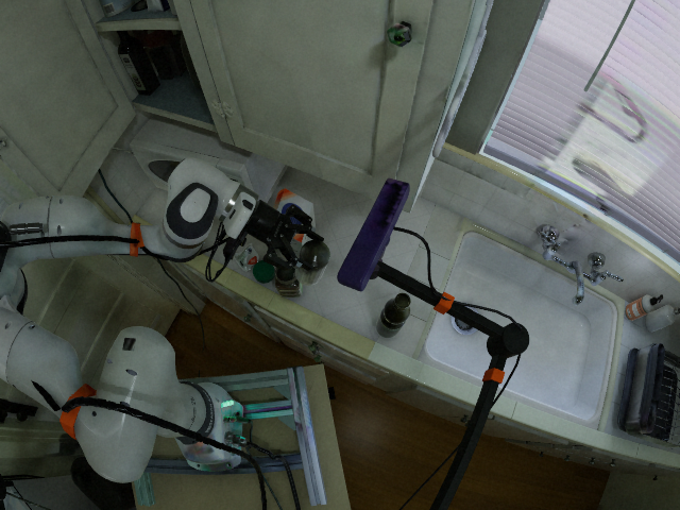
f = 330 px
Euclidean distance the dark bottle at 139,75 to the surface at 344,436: 180.1 centimeters
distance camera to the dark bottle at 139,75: 74.0 centimeters
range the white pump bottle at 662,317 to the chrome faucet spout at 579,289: 56.3 centimeters
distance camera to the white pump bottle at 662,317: 77.6 centimeters
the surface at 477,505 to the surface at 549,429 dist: 107.9 centimeters
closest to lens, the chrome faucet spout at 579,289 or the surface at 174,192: the surface at 174,192
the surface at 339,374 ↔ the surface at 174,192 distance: 141.1 centimeters
